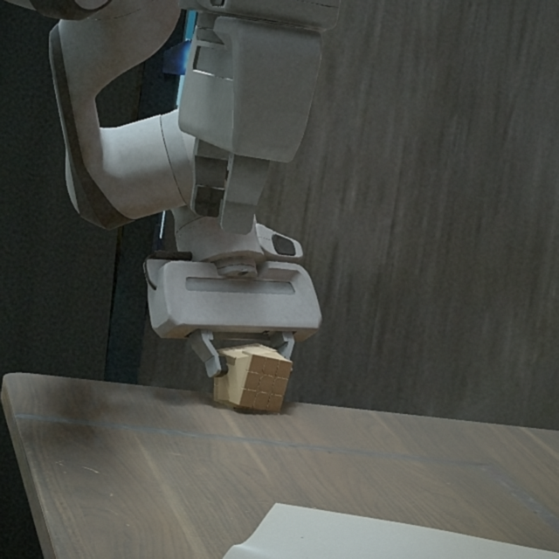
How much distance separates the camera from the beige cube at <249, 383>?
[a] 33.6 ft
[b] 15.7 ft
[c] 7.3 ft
[c]
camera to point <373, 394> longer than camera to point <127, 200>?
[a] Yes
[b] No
[a]
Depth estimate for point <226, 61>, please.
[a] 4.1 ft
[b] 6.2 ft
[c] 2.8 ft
[a]
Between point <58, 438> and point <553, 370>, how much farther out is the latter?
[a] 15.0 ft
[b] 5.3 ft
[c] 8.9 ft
[b]
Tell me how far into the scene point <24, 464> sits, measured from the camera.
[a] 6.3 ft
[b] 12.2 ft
[a]
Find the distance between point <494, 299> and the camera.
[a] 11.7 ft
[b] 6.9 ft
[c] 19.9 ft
[a]
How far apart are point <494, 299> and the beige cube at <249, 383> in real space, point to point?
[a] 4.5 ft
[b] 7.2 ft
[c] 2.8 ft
[a]
